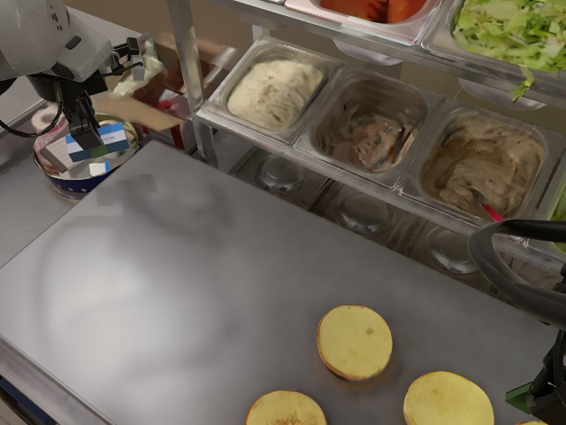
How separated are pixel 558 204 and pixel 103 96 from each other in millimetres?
800

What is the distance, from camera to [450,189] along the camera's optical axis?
0.699m

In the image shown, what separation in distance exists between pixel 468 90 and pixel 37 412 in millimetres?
1227

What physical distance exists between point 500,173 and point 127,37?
0.538 m

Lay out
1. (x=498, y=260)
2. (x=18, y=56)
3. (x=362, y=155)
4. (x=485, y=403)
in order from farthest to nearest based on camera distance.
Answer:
(x=362, y=155)
(x=485, y=403)
(x=18, y=56)
(x=498, y=260)

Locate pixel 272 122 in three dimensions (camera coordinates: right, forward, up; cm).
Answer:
(-1.5, 76.3, 13.5)

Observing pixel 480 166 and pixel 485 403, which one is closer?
pixel 485 403

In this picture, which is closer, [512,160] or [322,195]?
[512,160]

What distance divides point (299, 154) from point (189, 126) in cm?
32.1

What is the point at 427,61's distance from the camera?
51.1 cm

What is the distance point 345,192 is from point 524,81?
462 millimetres

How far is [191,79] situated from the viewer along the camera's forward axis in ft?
2.479

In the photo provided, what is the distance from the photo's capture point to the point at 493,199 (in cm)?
68.8

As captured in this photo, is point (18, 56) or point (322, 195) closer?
point (18, 56)

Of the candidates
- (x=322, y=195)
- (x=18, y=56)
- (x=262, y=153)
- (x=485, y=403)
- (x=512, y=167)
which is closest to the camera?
(x=18, y=56)

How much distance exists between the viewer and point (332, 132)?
0.788 meters

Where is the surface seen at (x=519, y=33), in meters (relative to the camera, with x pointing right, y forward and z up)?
(0.244, 0.522, 0.184)

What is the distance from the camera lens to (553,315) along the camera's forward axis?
8.23 inches

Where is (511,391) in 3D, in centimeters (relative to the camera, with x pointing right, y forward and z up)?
(19.6, 43.6, -15.4)

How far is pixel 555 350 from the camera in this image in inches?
11.25

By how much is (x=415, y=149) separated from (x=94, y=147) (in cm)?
45.1

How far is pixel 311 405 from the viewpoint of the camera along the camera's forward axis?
585mm

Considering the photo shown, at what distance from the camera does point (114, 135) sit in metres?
0.782
